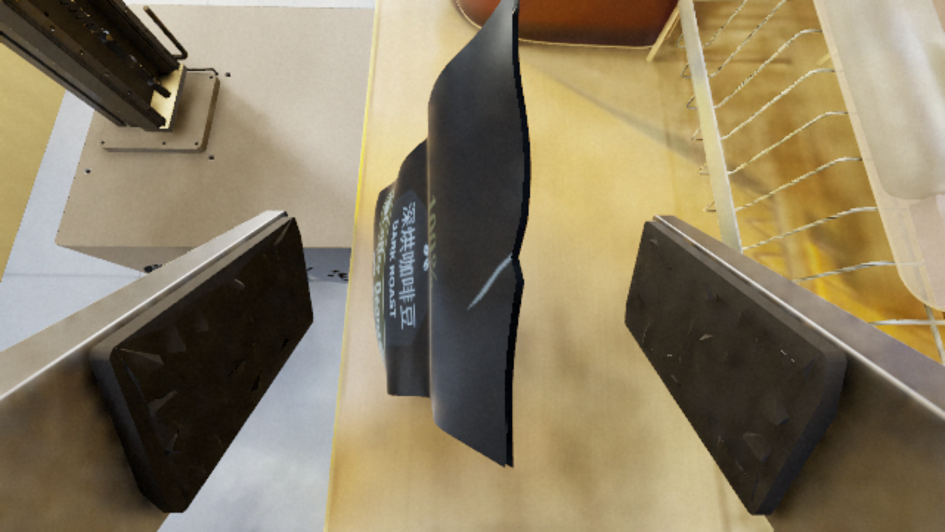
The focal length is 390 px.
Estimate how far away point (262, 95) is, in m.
0.776
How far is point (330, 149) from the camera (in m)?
0.746
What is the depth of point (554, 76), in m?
0.359
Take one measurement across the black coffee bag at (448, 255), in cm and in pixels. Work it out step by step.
Physical size ~ 11.9 cm
Edge pixels: (438, 425), (462, 48)
Size in the image = sqrt((462 - 438)**2 + (425 - 48)**2) = 378 px
